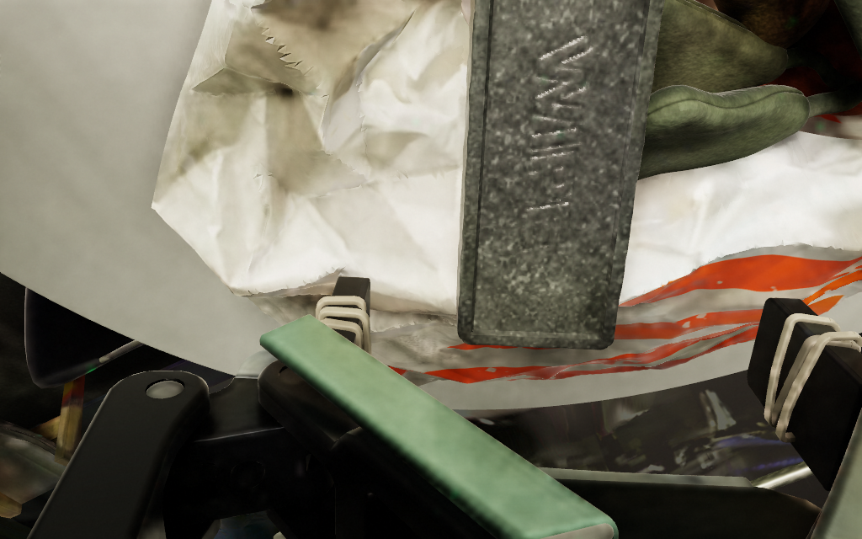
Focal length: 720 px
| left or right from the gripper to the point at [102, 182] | left |
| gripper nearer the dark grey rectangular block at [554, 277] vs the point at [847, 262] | the dark grey rectangular block at [554, 277] |
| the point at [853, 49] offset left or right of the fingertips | 11 centimeters to the right |
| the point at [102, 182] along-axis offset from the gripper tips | 12 centimeters |
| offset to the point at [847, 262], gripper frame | 11 centimeters to the right, 2 centimeters down and 7 centimeters forward |
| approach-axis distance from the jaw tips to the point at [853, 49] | 9 centimeters |
